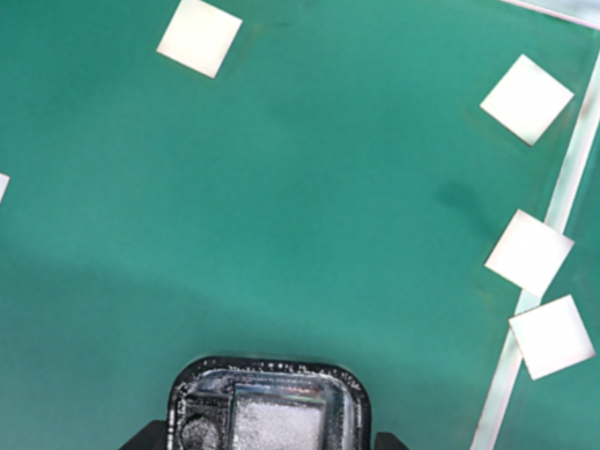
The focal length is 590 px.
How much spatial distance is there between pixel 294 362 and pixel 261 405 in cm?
1.3

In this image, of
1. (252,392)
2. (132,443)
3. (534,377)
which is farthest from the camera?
(534,377)

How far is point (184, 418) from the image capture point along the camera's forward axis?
11.0cm

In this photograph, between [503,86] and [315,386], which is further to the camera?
[503,86]

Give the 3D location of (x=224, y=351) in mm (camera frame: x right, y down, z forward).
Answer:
(-15, 24, 113)

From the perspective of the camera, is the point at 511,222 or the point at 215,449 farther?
the point at 511,222

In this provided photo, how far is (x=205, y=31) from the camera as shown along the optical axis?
0.463 feet

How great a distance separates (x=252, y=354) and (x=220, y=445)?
1.9 cm

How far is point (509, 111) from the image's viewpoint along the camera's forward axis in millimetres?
143

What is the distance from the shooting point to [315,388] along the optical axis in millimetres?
117

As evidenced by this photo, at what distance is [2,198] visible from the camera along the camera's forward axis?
13.8 cm

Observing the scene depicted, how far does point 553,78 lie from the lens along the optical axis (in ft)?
0.473

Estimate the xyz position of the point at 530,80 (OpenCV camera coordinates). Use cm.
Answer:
(5.3, -3.4, 14.4)

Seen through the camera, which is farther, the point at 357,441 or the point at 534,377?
the point at 534,377

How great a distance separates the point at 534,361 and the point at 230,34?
104 mm

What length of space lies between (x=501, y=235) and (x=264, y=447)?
7.3 cm

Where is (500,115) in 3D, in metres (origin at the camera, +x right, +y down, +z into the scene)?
(0.046, -0.025, 0.143)

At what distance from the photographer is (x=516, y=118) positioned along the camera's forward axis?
0.470 feet

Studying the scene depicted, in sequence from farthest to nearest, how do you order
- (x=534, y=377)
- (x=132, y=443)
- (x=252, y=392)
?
(x=534, y=377) → (x=252, y=392) → (x=132, y=443)

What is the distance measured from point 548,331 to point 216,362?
0.263ft

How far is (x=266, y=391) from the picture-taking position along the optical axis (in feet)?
0.381

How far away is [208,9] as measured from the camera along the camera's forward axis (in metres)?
0.141
